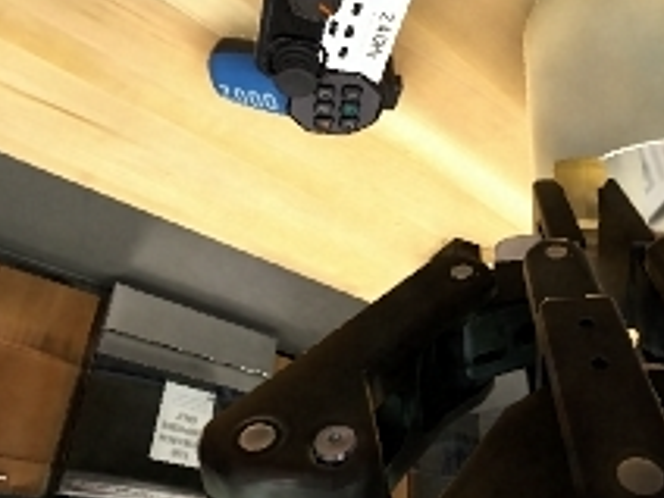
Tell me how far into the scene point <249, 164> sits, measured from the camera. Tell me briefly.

I'd say 428 millimetres.

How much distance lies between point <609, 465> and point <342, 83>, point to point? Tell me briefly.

The distance is about 261 millimetres.

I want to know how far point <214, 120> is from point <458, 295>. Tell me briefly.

approx 311 millimetres

